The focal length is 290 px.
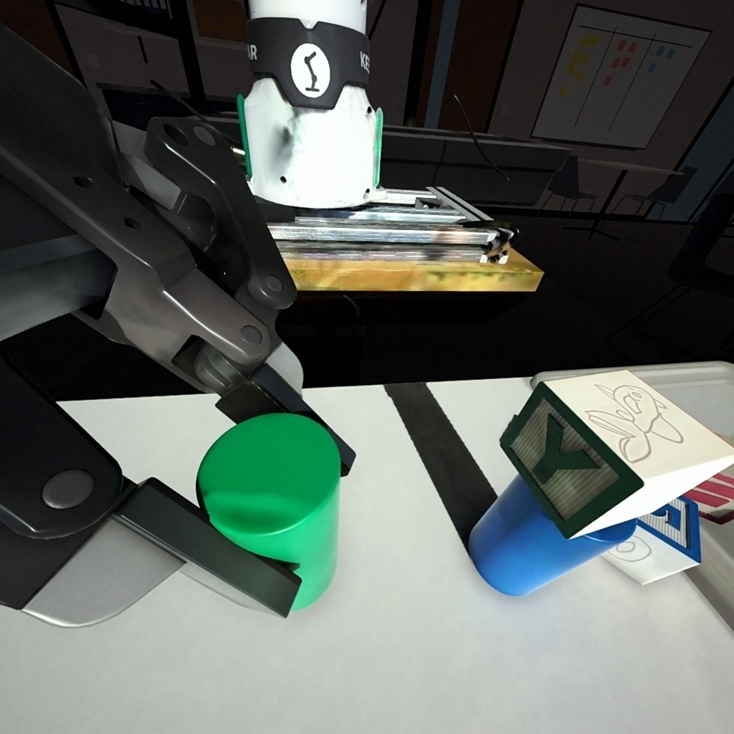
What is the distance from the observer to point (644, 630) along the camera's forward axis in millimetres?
111

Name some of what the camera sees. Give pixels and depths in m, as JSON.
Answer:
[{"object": "green cylinder", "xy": [266, 459], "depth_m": 0.062}, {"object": "cube", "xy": [568, 446], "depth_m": 0.073}, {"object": "blue cylinder", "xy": [507, 556], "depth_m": 0.102}]

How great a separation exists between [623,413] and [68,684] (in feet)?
0.583

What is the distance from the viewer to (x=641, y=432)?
67mm

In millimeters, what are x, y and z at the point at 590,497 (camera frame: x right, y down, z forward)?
(53, 31, 69)

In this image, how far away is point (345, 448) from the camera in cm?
8.2

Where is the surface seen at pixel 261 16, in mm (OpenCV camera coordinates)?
(-91, -305, 254)

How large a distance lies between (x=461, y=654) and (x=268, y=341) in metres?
0.125

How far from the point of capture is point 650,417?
0.231ft

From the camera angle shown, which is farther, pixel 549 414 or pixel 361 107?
pixel 361 107

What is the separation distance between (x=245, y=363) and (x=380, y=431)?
0.379 feet

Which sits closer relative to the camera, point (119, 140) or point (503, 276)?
point (119, 140)

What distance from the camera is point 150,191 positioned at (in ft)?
0.269

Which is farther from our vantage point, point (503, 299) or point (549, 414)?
point (503, 299)

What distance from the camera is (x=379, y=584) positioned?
115 millimetres

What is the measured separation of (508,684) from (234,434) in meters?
0.123

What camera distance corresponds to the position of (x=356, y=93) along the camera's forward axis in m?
0.296

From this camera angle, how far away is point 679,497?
4.82 inches
